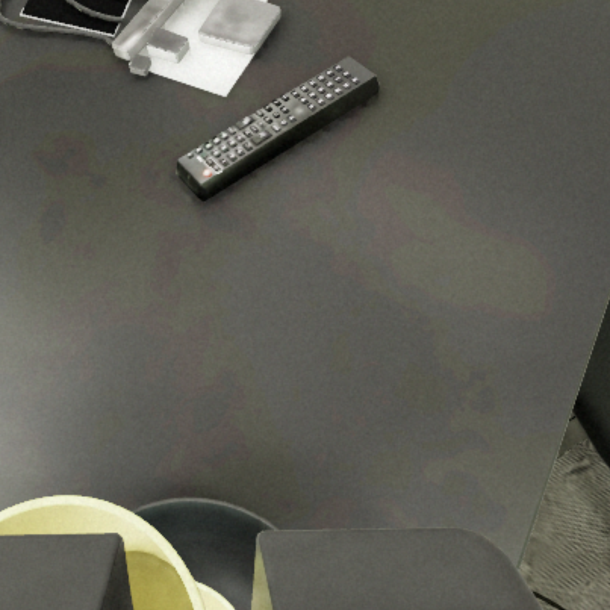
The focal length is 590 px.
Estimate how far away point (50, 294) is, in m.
0.504
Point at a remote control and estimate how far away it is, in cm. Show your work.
Position in the image: (227, 167)
Edges: (184, 184), (368, 69)
Apparent size = √((368 − 184)² + (184 − 69)²) = 217 px
Actual size ≈ 21.0 cm
Depth = focal length × actual size / apparent size = 590 × 21.0 / 217 = 57.1 cm
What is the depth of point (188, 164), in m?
0.532
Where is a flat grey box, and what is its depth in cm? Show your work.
Position in the image: (233, 26)
Edges: (209, 15), (270, 33)
Apparent size = √((270 − 209)² + (33 − 15)²) = 64 px
Actual size ≈ 7.1 cm
Depth = focal length × actual size / apparent size = 590 × 7.1 / 64 = 65.5 cm
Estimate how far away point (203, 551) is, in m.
0.376
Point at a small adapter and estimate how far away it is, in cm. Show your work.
Position in the image: (162, 40)
Edges: (149, 39), (187, 52)
Apparent size = √((187 − 149)² + (52 − 39)²) = 40 px
Actual size ≈ 4.2 cm
Depth = focal length × actual size / apparent size = 590 × 4.2 / 40 = 62.0 cm
